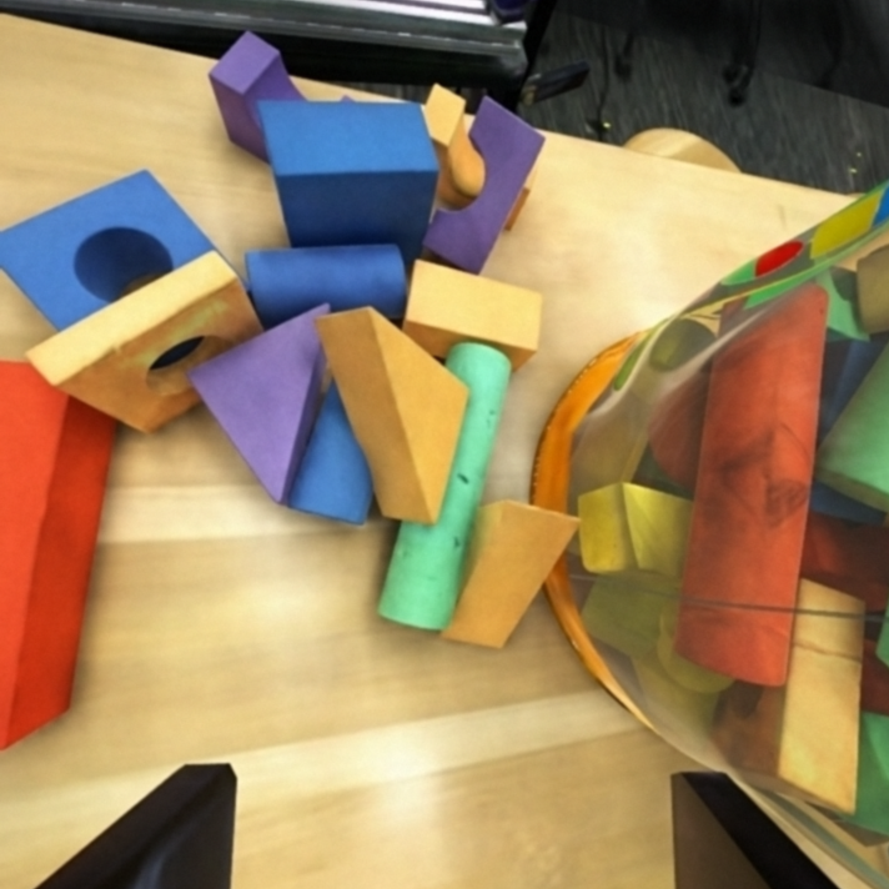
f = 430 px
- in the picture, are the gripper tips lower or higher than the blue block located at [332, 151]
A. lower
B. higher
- A. lower
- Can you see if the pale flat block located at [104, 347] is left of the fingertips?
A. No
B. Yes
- B. Yes
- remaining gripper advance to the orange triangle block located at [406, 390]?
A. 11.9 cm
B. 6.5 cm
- A. 11.9 cm
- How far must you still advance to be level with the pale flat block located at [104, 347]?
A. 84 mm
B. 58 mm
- A. 84 mm
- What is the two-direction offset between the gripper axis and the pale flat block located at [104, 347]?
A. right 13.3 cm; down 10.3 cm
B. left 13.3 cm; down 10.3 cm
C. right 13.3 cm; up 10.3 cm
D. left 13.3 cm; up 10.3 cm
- D. left 13.3 cm; up 10.3 cm
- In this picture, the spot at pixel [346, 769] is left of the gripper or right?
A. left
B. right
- A. left
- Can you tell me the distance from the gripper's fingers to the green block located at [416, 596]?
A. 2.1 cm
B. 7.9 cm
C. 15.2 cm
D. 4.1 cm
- C. 15.2 cm
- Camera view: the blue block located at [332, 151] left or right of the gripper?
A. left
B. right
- A. left
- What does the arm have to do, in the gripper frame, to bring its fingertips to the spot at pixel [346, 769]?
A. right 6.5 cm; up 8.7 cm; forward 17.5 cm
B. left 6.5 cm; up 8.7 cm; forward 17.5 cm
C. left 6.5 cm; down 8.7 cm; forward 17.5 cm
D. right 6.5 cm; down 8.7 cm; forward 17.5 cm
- C. left 6.5 cm; down 8.7 cm; forward 17.5 cm
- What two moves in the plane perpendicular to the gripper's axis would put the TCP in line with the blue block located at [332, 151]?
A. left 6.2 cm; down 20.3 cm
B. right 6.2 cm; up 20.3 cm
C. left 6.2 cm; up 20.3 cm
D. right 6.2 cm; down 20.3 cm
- C. left 6.2 cm; up 20.3 cm
